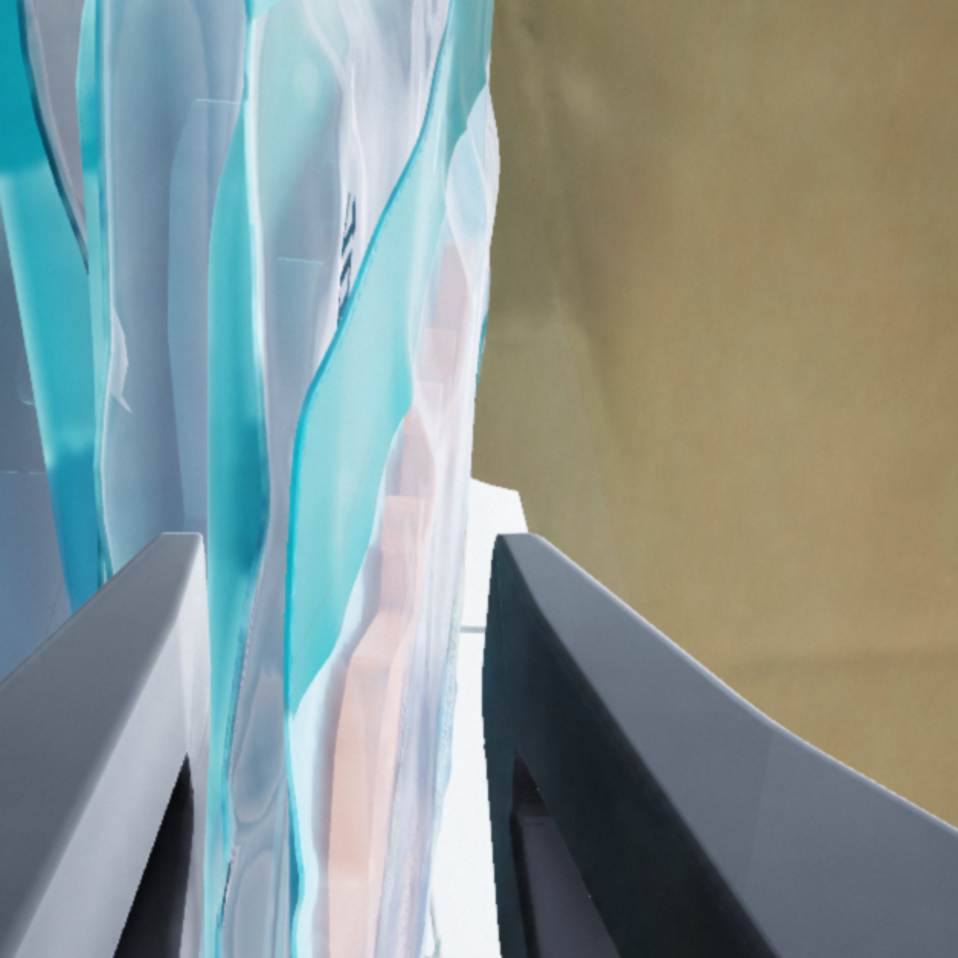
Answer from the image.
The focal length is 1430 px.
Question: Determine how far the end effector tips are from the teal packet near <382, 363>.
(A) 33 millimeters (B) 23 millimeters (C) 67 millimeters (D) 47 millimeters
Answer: (D) 47 millimeters

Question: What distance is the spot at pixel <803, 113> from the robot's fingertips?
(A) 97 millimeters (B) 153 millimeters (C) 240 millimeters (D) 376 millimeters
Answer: (C) 240 millimeters

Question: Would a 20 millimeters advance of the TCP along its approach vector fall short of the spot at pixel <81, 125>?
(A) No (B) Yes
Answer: (B) Yes

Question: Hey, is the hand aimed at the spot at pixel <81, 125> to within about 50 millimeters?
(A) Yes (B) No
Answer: (A) Yes

